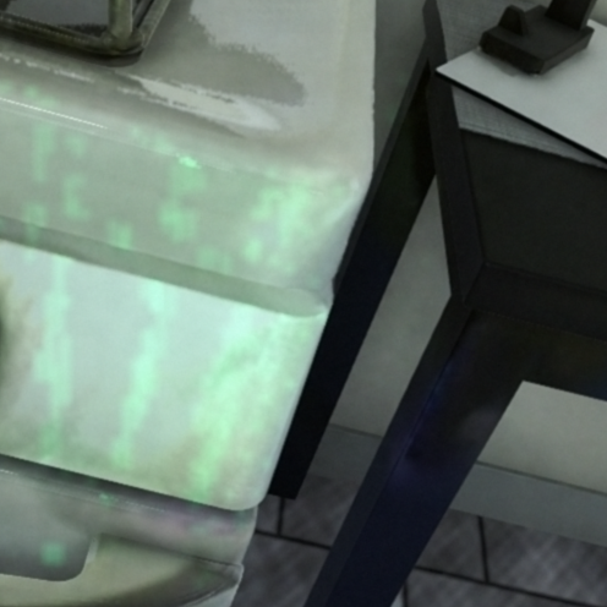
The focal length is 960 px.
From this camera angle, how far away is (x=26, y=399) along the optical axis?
282mm

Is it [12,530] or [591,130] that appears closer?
[12,530]

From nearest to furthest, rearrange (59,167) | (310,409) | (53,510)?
(59,167)
(53,510)
(310,409)

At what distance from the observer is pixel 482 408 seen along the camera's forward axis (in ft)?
2.20

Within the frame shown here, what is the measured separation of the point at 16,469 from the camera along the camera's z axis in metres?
0.30

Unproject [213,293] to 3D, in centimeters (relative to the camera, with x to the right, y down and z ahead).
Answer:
(-2.5, -0.3, 26.3)

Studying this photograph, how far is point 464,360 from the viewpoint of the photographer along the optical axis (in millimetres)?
646

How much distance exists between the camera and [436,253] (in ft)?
3.93

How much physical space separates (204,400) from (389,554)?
1.744 ft

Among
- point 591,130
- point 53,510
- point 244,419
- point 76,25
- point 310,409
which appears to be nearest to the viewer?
point 244,419

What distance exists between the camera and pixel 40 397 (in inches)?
11.07

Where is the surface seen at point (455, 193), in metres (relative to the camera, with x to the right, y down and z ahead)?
(0.108, -0.078, 0.689)

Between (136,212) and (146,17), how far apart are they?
0.09 meters

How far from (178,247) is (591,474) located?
126.1cm

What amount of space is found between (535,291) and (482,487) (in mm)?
883

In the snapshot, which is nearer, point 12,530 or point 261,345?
point 261,345

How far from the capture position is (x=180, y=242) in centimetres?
26.1

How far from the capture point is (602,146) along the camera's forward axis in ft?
2.44

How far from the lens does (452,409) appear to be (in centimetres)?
67.4

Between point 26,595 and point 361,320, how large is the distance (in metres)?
0.91

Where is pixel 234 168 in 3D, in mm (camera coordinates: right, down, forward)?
(-18, -35, 249)

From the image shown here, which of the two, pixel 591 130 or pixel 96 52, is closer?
pixel 96 52

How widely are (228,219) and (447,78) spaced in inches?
21.91
